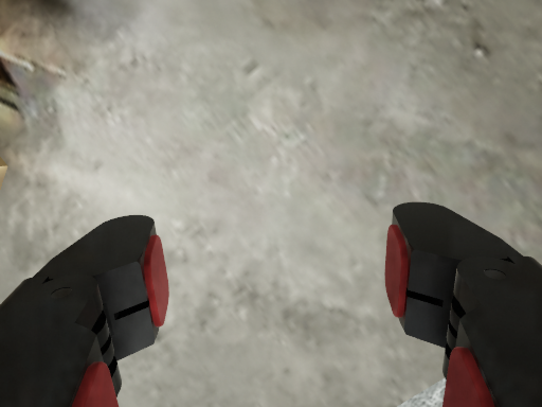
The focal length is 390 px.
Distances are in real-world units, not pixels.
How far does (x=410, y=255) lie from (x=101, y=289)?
0.111 metres

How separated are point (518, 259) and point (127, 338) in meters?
0.140

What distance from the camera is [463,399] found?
0.092 metres

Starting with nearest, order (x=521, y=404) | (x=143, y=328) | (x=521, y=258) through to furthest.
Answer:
(x=521, y=404) → (x=521, y=258) → (x=143, y=328)

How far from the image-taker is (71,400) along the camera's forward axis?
8.5 cm

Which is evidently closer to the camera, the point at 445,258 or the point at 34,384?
the point at 34,384

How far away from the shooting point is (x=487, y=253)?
5.24 inches

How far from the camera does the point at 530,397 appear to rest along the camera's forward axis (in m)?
0.077

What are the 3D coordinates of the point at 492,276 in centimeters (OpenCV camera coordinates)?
(6.8, 2.2, 11.8)

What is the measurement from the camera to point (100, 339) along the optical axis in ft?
0.406

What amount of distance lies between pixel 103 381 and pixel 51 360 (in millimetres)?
14

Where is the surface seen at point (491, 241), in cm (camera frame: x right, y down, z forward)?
(8.0, 1.4, 14.1)

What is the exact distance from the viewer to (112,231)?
0.166m

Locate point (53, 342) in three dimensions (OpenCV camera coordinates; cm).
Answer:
(-5.6, 3.6, 9.9)

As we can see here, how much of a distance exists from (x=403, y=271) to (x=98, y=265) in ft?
0.366

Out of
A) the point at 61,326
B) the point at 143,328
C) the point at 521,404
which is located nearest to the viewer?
the point at 521,404

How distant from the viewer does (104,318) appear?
0.425 ft

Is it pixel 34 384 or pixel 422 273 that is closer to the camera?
pixel 34 384

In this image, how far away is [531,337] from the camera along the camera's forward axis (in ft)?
0.304

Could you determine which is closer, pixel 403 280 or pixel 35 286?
pixel 35 286

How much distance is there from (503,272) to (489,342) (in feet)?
0.117

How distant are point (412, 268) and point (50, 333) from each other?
117 mm

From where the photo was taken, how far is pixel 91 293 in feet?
0.393
